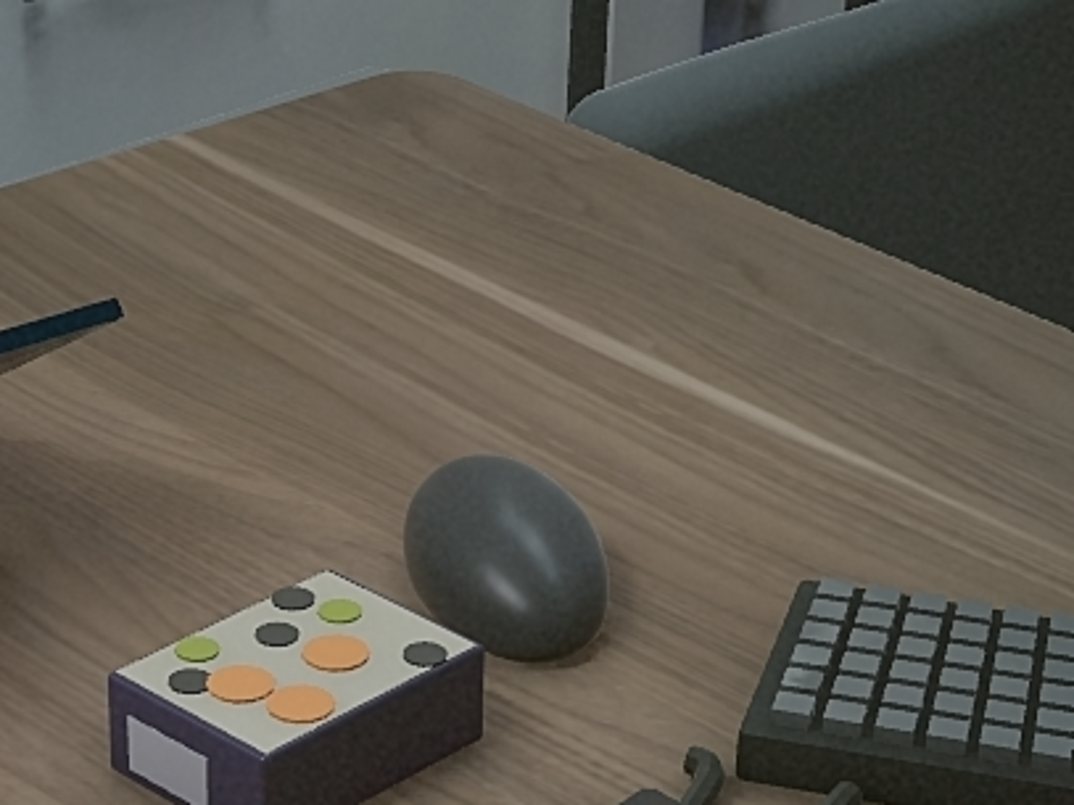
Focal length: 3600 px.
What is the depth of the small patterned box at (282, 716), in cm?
119.0
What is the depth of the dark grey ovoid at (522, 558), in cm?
131.2
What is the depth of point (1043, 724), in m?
1.170
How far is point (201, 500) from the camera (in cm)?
135.0
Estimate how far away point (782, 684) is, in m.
1.191
